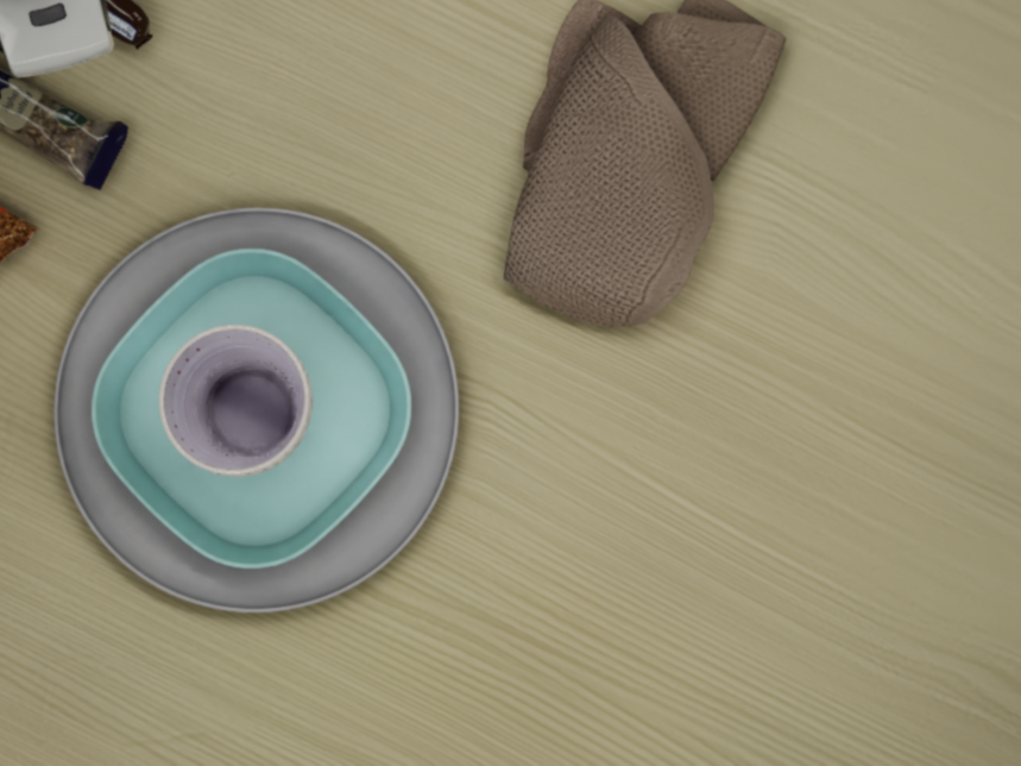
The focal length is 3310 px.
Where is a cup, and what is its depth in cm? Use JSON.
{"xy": [209, 390], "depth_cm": 213.2}
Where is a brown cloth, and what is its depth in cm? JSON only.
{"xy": [692, 99], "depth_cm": 216.3}
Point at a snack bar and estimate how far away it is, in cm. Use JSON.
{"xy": [48, 137], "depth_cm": 217.5}
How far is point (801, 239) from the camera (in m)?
2.17
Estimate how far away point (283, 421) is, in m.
2.13
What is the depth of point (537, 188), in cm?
214.6
